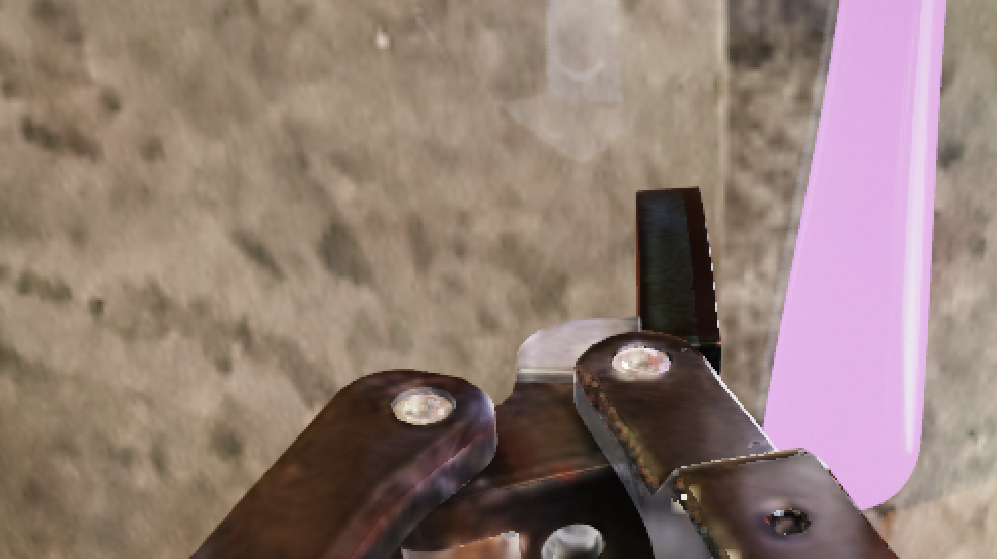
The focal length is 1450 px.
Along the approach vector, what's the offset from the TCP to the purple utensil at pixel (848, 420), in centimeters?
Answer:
1.8 centimeters
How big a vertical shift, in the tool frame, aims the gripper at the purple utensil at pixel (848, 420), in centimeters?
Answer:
Down by 3.3 centimeters
